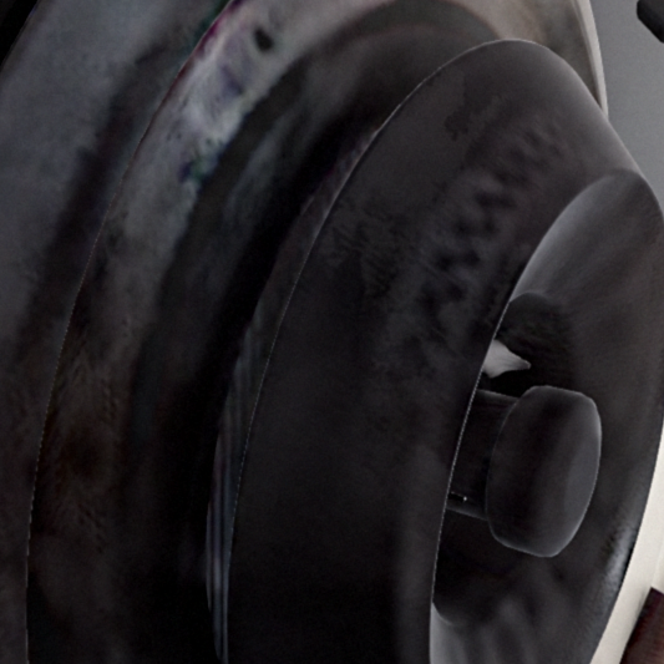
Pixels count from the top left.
If I'm looking through this camera, how far away is pixel (219, 201) (cm)?
13.4 centimeters

Report the depth value at the burner cap at (354, 563). (Unit: cm)
12.6 centimeters

Give me the difference in range between pixel (496, 593) and pixel (305, 319), the first being farther. (Unit: cm)
6.7 centimeters

I'd like the distance from the camera to pixel (550, 91). (Unit: cm)
15.8 centimeters

